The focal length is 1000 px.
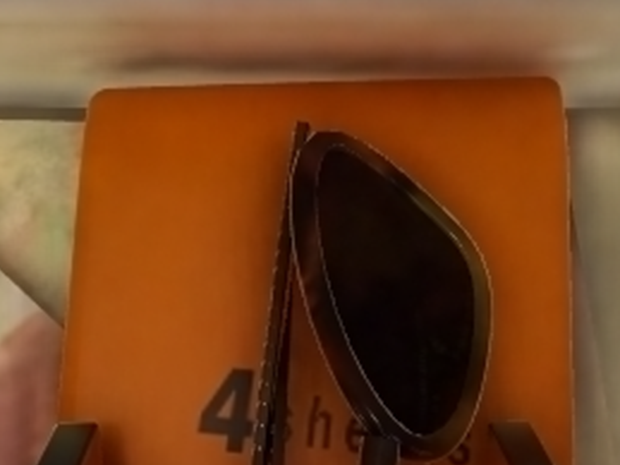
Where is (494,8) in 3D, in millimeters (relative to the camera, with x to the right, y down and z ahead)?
(35, -43, 195)

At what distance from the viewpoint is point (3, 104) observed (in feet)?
0.78

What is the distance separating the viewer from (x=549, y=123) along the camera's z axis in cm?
21.0

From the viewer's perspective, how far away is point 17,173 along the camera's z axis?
22.6cm

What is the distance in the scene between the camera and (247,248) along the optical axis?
0.648ft

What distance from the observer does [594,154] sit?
0.740 feet

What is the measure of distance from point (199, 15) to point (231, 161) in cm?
2.9

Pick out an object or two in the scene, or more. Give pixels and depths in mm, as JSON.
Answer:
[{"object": "dark sunglasses", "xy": [408, 322], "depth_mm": 181}]

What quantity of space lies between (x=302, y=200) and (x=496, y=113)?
0.05 meters

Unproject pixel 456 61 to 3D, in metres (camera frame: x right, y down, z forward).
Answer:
(0.031, -0.036, 0.215)

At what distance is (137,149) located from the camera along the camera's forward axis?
0.20 m

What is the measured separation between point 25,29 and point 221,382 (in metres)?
0.08

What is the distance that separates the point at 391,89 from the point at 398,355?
6.5cm

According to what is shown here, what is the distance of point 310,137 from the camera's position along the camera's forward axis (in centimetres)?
19.3

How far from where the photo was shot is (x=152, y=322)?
0.631ft
